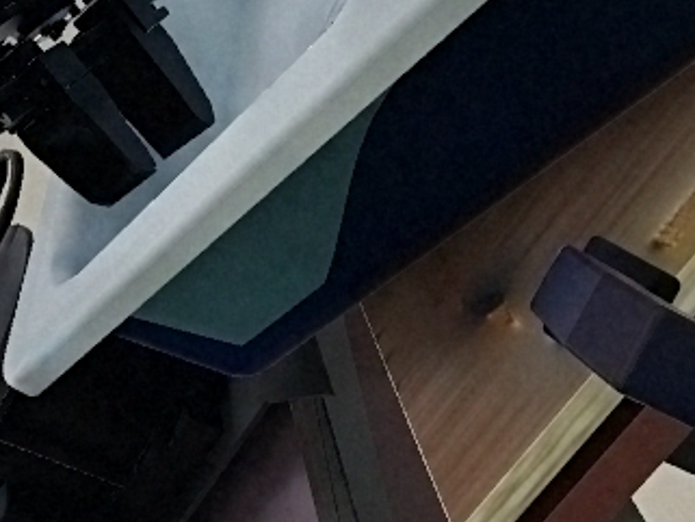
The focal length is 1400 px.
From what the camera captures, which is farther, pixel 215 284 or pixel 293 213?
pixel 215 284

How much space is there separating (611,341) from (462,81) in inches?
3.79

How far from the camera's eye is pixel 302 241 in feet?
1.34

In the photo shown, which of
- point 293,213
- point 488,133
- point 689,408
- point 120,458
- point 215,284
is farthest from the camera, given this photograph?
point 120,458

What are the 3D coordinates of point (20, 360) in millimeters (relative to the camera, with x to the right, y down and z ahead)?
(-104, 32, 446)

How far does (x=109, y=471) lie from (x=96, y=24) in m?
0.18

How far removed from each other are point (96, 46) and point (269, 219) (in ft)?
0.32

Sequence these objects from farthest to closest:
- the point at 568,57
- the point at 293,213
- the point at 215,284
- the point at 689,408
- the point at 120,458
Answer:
the point at 120,458
the point at 215,284
the point at 293,213
the point at 568,57
the point at 689,408

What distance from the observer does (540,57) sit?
34.0 cm

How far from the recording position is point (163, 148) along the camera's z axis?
47.0cm

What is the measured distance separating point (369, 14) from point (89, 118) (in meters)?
0.13

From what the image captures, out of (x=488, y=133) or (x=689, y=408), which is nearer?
(x=689, y=408)

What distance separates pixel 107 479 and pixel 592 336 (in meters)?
0.30

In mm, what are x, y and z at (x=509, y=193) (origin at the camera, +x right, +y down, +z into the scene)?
(45, -19, 391)

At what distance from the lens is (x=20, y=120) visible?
0.42 m

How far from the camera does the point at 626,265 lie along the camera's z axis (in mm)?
330

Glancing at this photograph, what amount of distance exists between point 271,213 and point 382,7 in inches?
3.80

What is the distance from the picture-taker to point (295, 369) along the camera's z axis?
0.52 m

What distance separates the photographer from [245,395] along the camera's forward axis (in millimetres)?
548

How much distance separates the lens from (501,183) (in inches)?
15.07

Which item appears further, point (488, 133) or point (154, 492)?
point (154, 492)

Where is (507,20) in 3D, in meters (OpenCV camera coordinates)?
(0.038, -0.057, 0.330)

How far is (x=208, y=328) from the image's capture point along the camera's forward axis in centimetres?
45.1
